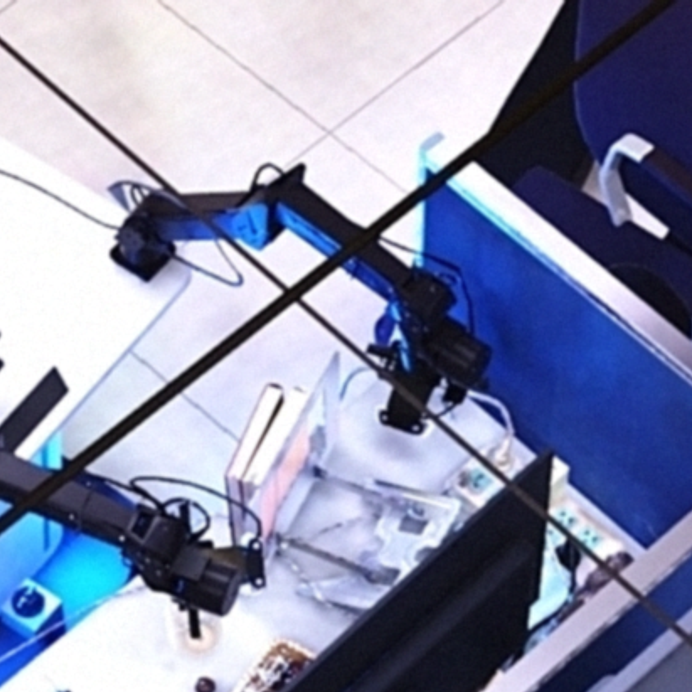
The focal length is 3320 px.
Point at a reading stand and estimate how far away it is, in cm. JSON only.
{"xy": [362, 591], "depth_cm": 429.5}
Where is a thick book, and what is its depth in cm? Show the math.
Pixel: (268, 455)
Edges: (242, 497), (302, 388)
Apparent size = √((302 − 242)² + (497 − 388)²) = 124 px
True size ≈ 16.4 cm
Distance from the camera = focal length × true size ÷ apparent size = 3320 × 16.4 ÷ 124 = 439.1 cm
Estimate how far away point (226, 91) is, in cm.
569.8
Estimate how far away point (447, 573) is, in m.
3.820
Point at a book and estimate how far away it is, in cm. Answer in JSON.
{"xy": [273, 396], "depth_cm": 421.2}
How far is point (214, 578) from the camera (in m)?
3.984
